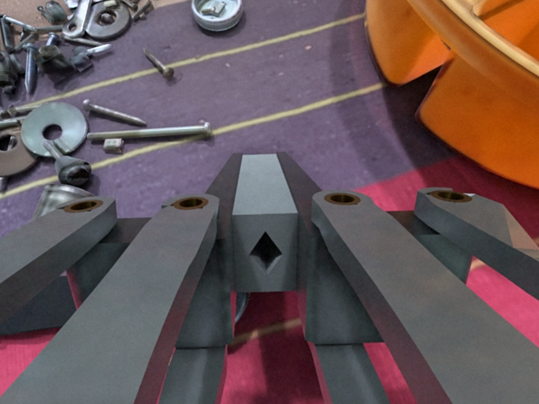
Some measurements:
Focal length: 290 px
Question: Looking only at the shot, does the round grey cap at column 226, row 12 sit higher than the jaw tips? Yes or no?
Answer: yes

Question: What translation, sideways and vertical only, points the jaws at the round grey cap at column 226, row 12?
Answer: 0.017 m to the left and 0.075 m up

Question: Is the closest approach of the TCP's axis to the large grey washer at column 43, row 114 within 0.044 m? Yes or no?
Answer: no

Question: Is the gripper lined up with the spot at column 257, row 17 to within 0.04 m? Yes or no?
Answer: no

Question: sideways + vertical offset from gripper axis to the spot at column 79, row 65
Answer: 0.091 m to the left and 0.046 m up

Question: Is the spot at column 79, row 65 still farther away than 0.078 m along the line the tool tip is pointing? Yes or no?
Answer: no

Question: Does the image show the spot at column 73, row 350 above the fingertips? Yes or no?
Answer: no

